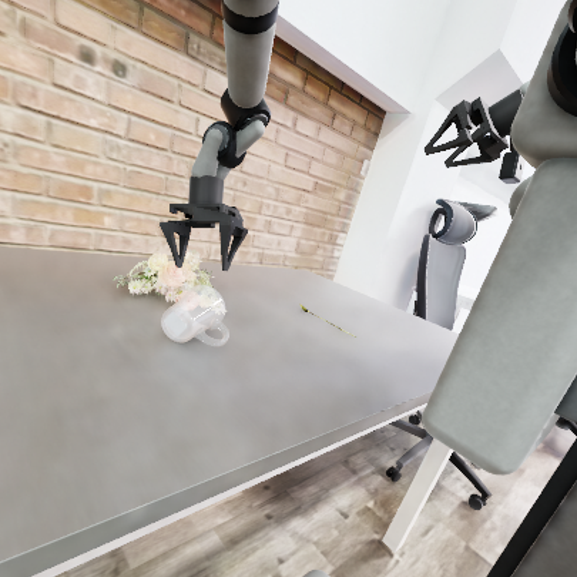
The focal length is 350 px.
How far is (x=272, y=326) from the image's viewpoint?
73.9 centimetres

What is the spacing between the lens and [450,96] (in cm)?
147.2

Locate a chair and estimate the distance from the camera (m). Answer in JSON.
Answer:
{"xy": [459, 224], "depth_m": 1.664}

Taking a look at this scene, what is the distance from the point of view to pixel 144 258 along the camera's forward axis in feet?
3.334

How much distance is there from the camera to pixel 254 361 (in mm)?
557

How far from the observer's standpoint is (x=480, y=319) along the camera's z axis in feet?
1.148

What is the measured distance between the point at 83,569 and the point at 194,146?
3.925ft

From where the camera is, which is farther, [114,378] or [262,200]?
[262,200]

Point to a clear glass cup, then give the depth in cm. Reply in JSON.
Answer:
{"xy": [207, 312], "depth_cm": 56.7}

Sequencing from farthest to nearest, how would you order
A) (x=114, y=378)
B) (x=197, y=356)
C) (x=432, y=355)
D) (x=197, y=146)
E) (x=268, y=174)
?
(x=268, y=174)
(x=197, y=146)
(x=432, y=355)
(x=197, y=356)
(x=114, y=378)

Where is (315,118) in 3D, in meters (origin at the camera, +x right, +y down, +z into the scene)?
(0.081, -0.589, 1.330)

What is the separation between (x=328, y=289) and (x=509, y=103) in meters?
0.734

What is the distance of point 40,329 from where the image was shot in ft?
1.521

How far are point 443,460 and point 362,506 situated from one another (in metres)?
0.447

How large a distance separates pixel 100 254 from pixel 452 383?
0.911m

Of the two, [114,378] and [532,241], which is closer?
[532,241]

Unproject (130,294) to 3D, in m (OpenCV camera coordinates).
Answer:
(-0.331, 0.016, 0.698)

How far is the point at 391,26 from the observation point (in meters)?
1.269

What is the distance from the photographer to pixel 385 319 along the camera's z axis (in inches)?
41.68
